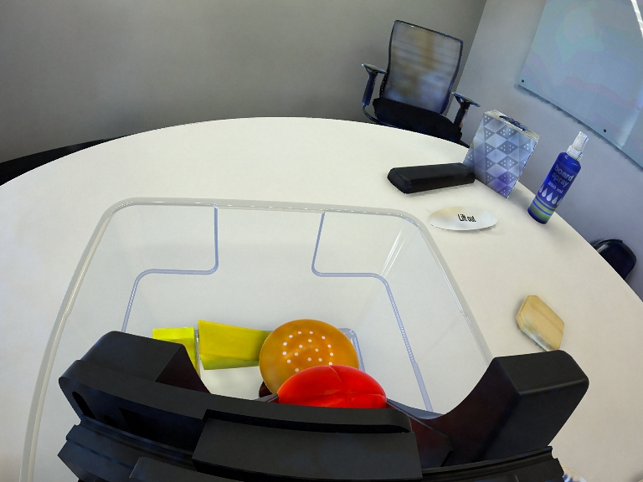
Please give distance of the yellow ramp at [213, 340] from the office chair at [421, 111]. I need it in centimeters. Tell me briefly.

About 180.9cm.

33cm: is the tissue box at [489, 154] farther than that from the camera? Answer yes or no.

Yes

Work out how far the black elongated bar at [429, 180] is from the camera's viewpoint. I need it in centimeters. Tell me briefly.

The camera is 46.6cm from the black elongated bar at [429, 180].

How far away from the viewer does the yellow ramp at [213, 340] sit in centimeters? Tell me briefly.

20.1cm, roughly.

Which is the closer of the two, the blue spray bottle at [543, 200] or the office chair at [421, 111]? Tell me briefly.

I'd say the blue spray bottle.

